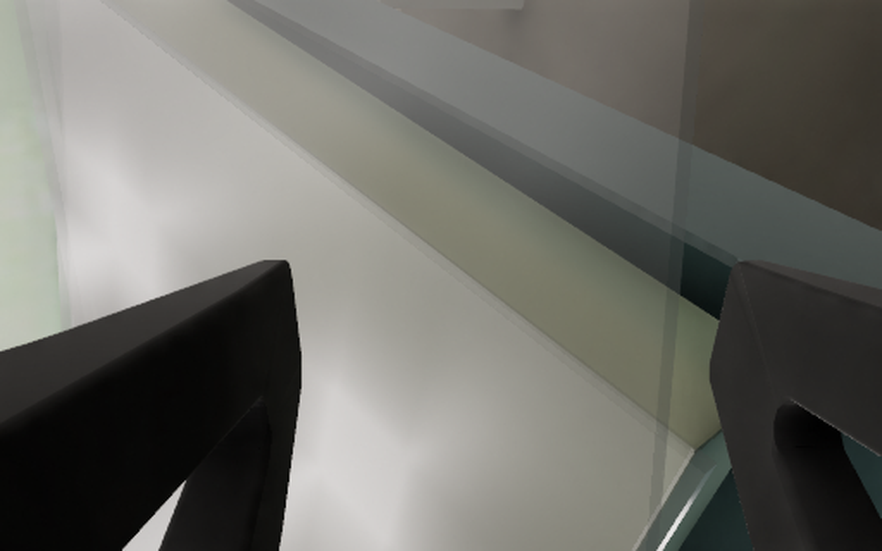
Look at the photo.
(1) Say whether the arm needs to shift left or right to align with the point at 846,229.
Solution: right
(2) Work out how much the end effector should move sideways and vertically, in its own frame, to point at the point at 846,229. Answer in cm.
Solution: right 5.8, then down 1.2
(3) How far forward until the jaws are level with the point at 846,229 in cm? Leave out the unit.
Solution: 4.2
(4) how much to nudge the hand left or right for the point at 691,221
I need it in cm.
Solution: right 3.0
